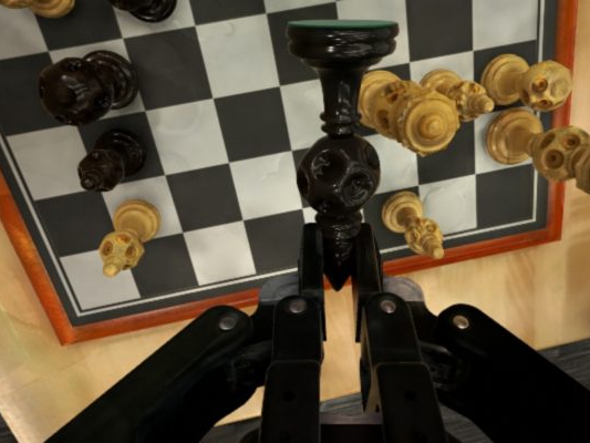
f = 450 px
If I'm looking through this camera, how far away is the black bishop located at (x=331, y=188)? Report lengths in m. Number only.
0.135
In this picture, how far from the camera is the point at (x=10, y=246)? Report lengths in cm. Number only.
31.3
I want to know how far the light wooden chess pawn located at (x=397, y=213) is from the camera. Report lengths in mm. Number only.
293
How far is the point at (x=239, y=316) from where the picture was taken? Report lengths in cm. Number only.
11.8
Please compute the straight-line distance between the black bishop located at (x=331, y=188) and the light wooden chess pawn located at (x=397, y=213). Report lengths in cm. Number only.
16.8
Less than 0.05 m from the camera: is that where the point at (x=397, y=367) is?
Nope
